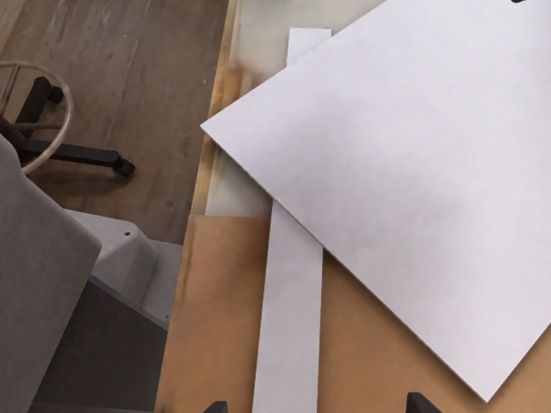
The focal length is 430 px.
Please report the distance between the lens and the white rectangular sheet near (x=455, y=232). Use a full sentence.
The camera is 18.3 centimetres from the white rectangular sheet near (x=455, y=232).
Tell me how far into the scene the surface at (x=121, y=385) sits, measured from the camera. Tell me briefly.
Approximately 50.8 centimetres.
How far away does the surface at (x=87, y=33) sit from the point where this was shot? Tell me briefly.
Looks like 158.3 centimetres.
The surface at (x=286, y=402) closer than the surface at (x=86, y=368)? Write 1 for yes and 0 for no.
1
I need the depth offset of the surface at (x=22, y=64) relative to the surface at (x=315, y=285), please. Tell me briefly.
About 104.5 centimetres further away.
